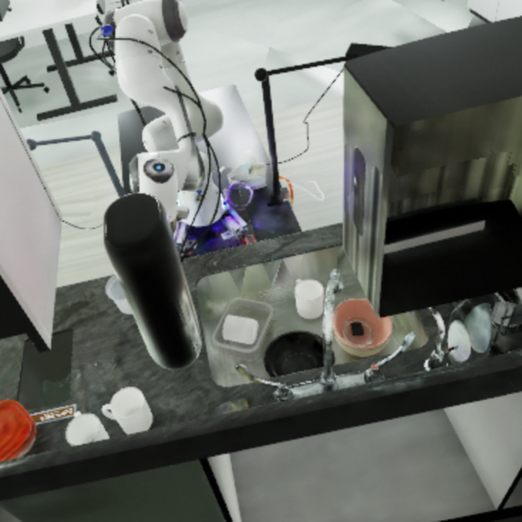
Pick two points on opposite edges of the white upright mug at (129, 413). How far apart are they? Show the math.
Real size ≈ 8.0 cm
Opposite edges: (119, 424), (144, 399)
Size in the image = sqrt((144 - 119)^2 + (424 - 399)^2) = 35 px
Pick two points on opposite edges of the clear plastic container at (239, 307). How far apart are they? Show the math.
Real size ≈ 17.7 cm
Opposite edges: (231, 355), (253, 300)
Size in the image = sqrt((253 - 231)^2 + (355 - 300)^2) = 59 px
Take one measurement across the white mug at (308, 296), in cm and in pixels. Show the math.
Real size ≈ 11.3 cm
Opposite edges: (308, 279), (308, 318)
Size in the image = 318 - 279 = 39 px
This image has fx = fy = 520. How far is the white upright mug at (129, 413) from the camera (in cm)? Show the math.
Distance = focal length * real size / size in the image = 520 * 8.0 / 35 = 118.9 cm
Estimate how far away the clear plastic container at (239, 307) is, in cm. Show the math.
Distance = focal length * real size / size in the image = 520 * 17.7 / 59 = 156.0 cm
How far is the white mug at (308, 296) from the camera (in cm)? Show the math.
Distance = focal length * real size / size in the image = 520 * 11.3 / 39 = 150.7 cm
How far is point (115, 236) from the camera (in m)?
0.721
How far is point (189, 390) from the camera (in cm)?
124.9
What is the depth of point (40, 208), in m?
0.938
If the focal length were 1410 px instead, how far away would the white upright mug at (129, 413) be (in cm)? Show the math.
Distance = focal length * real size / size in the image = 1410 * 8.0 / 35 = 322.3 cm
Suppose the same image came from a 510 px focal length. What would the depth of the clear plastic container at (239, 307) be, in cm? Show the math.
Distance = focal length * real size / size in the image = 510 * 17.7 / 59 = 153.0 cm
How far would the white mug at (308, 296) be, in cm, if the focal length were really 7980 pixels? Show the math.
Distance = focal length * real size / size in the image = 7980 * 11.3 / 39 = 2312.2 cm
